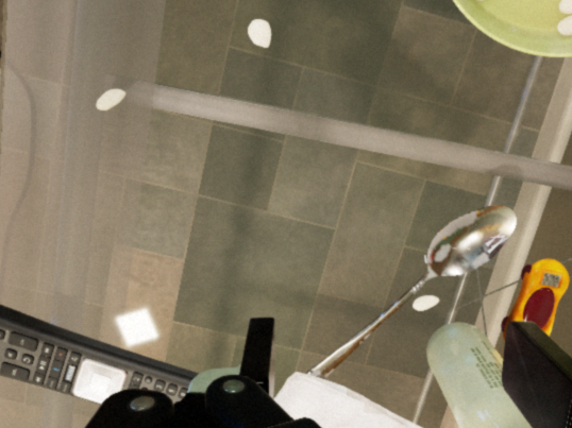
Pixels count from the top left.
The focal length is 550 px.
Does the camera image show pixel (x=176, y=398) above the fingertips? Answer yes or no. No.
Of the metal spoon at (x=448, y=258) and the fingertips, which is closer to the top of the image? The metal spoon at (x=448, y=258) is closer to the top edge than the fingertips.
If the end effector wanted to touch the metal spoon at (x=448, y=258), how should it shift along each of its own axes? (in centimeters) Using the gripper's own axes, the move from the fingertips to the metal spoon at (x=448, y=258) is 8.7 cm right, 4.9 cm down and 23.4 cm forward.
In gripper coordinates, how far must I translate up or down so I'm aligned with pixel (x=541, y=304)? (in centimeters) The TCP, moving up or down in the gripper's frame to center on pixel (x=541, y=304), needs to go 7.9 cm down.
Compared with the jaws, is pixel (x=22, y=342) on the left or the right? Left for pixel (x=22, y=342).
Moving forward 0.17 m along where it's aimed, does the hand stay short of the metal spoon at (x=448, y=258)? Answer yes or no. yes
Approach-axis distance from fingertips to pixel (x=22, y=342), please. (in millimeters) Still 205 mm.
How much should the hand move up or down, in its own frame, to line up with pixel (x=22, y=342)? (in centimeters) For the arm to point straight at pixel (x=22, y=342), its up/down shift in the tool frame is 10.4 cm down.
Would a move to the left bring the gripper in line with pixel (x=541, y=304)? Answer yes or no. no
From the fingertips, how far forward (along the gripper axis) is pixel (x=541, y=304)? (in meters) Close to 0.219 m.
